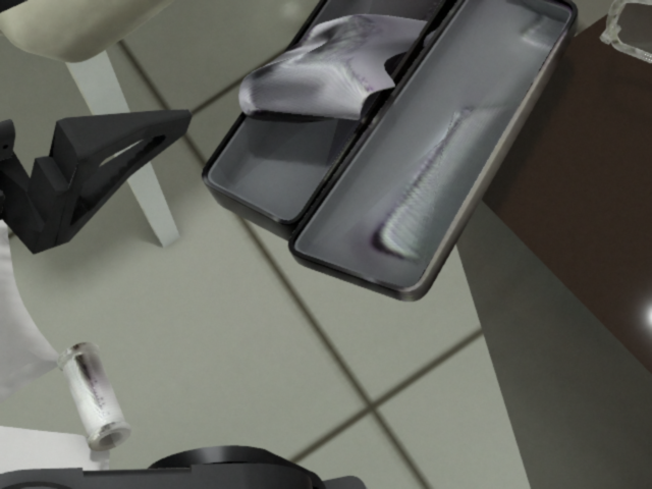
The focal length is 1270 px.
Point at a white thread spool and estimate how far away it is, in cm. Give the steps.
Location: (75, 359)
Edge pixels: (73, 345), (114, 447)
Size in pixels = sqrt((114 - 73)^2 + (447 - 345)^2) = 110 px
Physical size ≈ 5.3 cm
Depth = focal length * physical size / size in pixels = 1270 * 5.3 / 110 = 61.2 cm
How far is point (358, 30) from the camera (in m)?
0.632
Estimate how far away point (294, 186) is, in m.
0.646
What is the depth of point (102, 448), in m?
0.607
